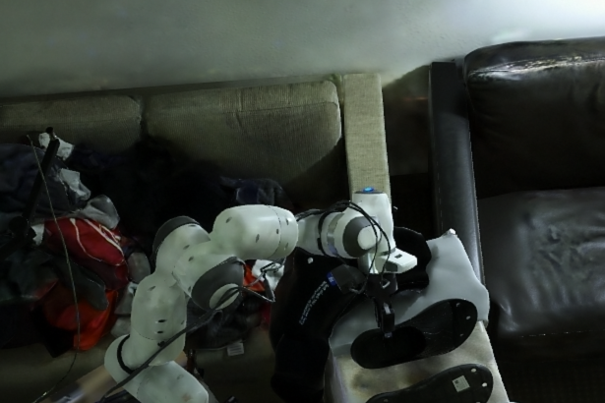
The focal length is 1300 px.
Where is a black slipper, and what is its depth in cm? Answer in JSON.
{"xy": [448, 325], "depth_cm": 290.2}
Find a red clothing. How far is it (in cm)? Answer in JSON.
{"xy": [90, 235], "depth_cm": 361.5}
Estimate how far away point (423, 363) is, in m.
2.976
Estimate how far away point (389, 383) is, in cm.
295.5
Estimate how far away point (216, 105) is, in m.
3.708
